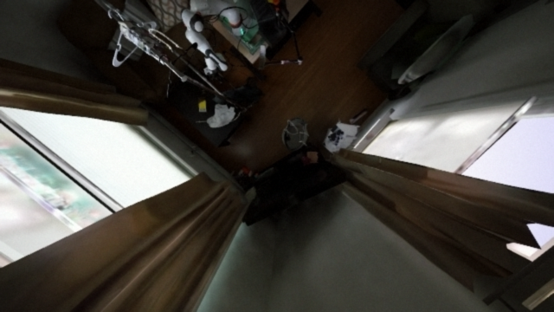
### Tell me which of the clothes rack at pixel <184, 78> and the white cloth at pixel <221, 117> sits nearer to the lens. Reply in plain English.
The clothes rack is nearer the lens.

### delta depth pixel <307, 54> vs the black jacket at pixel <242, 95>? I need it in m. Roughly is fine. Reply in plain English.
Something like 0.3 m.

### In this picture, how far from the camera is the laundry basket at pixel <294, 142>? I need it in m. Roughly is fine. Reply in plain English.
The laundry basket at pixel <294, 142> sits about 2.6 m away.

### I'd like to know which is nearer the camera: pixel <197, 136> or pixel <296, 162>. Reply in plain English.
Pixel <296, 162> is nearer.

